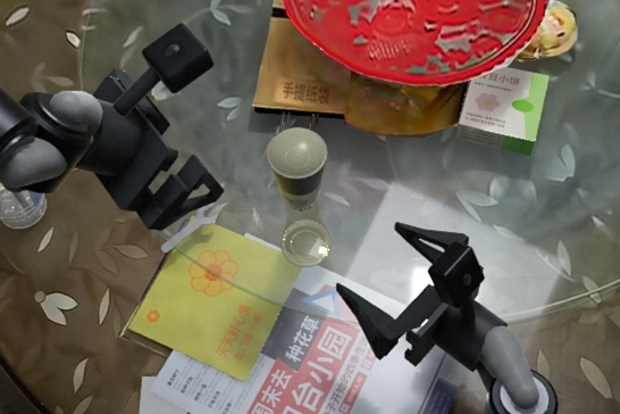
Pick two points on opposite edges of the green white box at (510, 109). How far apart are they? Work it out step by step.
True size ≈ 8.6 cm
Edges: (465, 99), (540, 116)
Size in the image = √((540 - 465)² + (116 - 99)²) = 77 px
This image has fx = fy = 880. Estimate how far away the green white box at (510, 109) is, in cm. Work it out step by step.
Distance from the camera = focal length · true size / size in the image = 880 · 8.6 / 77 = 98.3 cm
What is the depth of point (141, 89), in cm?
69.0
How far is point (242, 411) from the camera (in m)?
0.92
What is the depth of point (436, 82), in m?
0.98
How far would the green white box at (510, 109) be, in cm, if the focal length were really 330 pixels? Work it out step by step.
Distance from the camera = focal length · true size / size in the image = 330 · 8.6 / 77 = 36.9 cm
